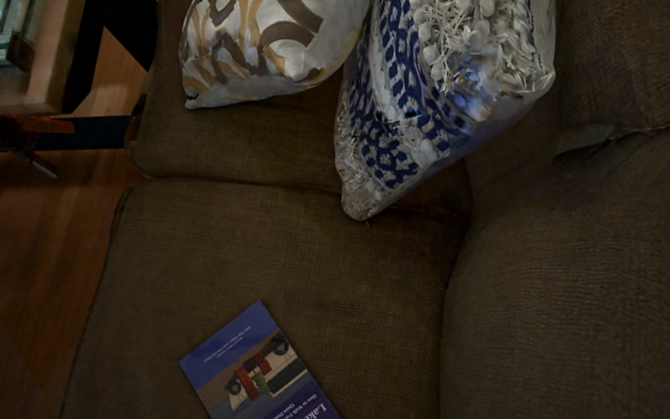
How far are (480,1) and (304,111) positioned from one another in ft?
1.54

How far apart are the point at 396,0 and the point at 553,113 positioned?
0.23m

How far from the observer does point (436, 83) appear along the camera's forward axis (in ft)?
1.65

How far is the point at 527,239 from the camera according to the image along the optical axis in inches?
19.84

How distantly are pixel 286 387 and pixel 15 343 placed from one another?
1.02 m

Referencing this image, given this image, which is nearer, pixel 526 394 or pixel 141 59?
pixel 526 394

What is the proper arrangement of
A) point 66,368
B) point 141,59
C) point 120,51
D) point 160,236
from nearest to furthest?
point 160,236, point 141,59, point 66,368, point 120,51

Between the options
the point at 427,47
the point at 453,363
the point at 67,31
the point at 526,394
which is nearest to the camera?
the point at 526,394

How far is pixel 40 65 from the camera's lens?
0.66m

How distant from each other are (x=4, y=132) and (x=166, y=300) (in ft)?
1.09

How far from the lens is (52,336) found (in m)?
1.33

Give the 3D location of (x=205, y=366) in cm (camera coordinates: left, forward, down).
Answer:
(19.4, 74.0, 23.6)

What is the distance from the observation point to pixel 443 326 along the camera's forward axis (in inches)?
27.59

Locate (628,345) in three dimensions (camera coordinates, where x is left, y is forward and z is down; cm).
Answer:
(-22.3, 37.3, 10.3)

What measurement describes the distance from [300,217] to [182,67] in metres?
0.33

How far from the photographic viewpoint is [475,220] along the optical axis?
70.1 cm

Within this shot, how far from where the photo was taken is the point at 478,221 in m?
0.68

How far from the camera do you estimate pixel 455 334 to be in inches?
23.85

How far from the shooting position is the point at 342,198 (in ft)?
2.63

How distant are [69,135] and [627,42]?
4.506 feet

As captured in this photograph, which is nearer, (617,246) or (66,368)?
(617,246)

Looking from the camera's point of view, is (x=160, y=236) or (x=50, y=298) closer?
(x=160, y=236)

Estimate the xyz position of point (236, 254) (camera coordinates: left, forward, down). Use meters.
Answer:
(0.160, 0.799, 0.073)
